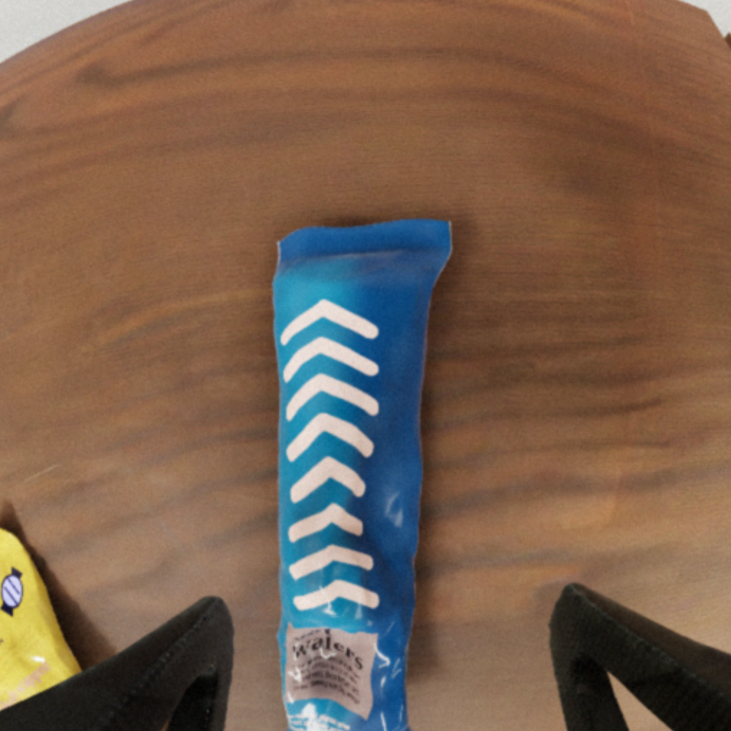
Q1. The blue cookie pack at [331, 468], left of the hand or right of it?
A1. Left, I think.

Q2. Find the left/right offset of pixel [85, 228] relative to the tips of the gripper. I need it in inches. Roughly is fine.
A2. It's 5 inches to the left.

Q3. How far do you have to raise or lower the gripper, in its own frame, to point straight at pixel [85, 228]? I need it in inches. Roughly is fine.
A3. It's 4 inches up in the gripper's frame.

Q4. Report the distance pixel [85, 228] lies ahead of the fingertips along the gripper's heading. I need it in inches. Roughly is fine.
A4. 5 inches.

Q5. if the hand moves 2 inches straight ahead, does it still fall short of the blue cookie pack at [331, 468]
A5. no

